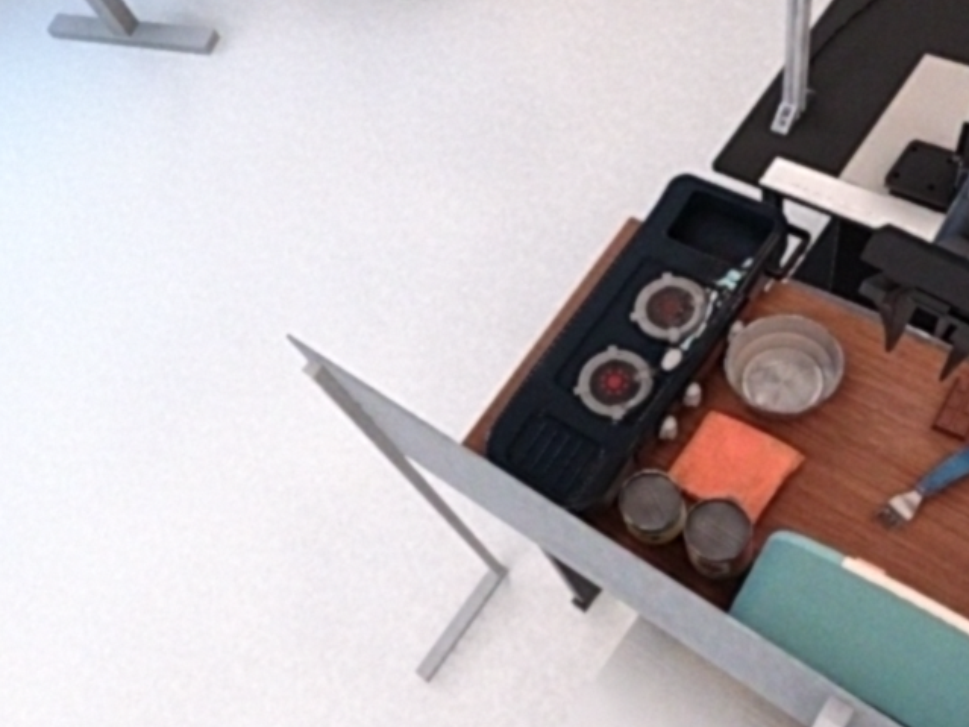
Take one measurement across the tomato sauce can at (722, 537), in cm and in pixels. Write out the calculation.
Real size ≈ 6.4 cm
Edges: (687, 546), (751, 531)
Apparent size = √((751 − 687)² + (546 − 531)²) = 66 px
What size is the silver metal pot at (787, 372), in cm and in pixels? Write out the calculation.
Real size ≈ 12.2 cm
Edges: (745, 403), (822, 326)
Apparent size = √((822 − 745)² + (403 − 326)²) = 109 px
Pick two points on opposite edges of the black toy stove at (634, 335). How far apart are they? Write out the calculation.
Real size ≈ 16.6 cm
Edges: (583, 299), (699, 382)
Apparent size = √((699 − 583)² + (382 − 299)²) = 143 px
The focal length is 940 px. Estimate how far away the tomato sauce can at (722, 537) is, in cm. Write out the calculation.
Distance = focal length × real size / apparent size = 940 × 6.4 / 66 = 91.2 cm
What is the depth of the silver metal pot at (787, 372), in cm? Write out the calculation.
Distance = focal length × real size / apparent size = 940 × 12.2 / 109 = 105.2 cm
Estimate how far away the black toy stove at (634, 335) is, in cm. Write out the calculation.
Distance = focal length × real size / apparent size = 940 × 16.6 / 143 = 109.1 cm
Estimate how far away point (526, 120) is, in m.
2.249
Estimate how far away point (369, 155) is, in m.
2.364
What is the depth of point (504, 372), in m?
1.990
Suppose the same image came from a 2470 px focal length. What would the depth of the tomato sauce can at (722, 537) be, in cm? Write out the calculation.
Distance = focal length × real size / apparent size = 2470 × 6.4 / 66 = 239.5 cm
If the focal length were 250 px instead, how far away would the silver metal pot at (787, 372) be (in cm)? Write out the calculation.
Distance = focal length × real size / apparent size = 250 × 12.2 / 109 = 28.0 cm
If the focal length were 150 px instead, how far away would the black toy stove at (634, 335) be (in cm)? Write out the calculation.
Distance = focal length × real size / apparent size = 150 × 16.6 / 143 = 17.4 cm
